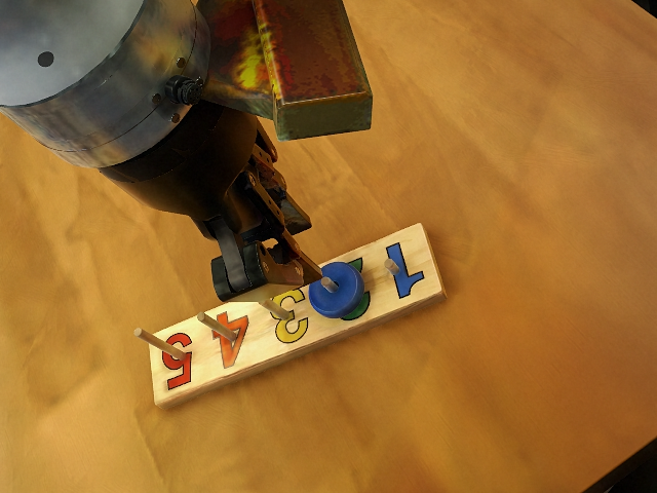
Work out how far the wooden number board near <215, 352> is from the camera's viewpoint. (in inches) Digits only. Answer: 22.9
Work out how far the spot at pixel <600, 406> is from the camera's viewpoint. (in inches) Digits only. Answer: 18.5
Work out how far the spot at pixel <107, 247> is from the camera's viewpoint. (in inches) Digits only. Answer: 27.0
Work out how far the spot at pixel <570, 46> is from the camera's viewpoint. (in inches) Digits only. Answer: 22.8
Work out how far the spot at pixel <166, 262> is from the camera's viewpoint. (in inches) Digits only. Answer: 25.6
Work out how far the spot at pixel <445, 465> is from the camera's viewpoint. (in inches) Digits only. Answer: 19.4
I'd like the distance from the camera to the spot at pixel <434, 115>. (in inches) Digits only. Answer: 23.7
